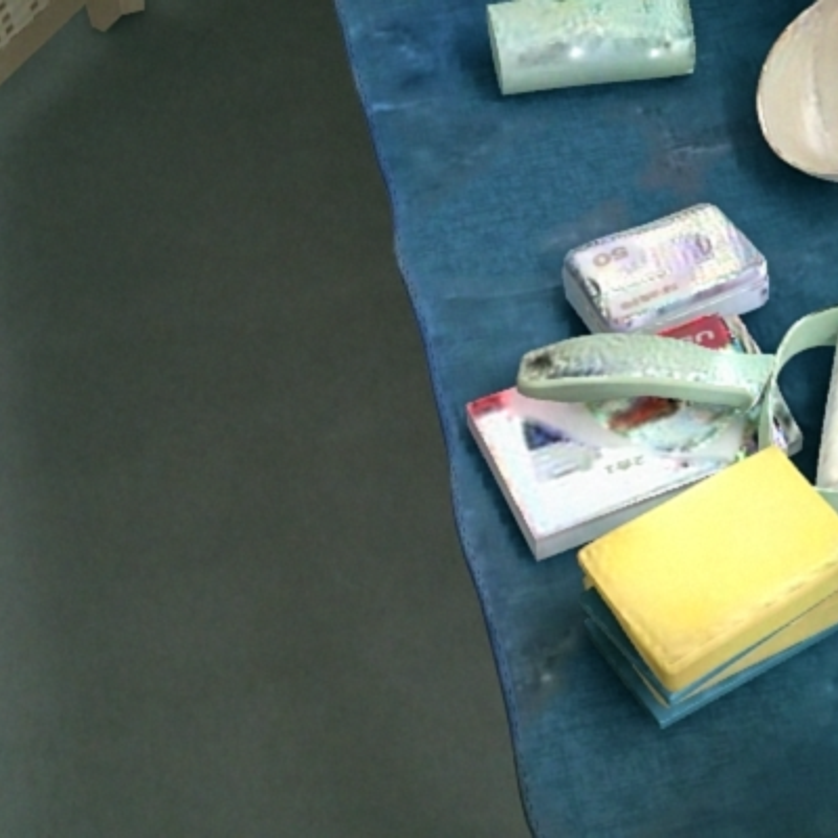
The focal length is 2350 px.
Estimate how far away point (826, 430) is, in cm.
107.9
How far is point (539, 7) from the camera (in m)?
1.244
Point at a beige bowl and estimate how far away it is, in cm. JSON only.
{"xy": [816, 97], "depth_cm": 123.1}
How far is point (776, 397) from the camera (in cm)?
111.5
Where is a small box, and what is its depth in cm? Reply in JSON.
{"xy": [625, 271], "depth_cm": 114.9}
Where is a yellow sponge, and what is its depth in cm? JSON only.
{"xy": [763, 570], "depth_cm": 99.7}
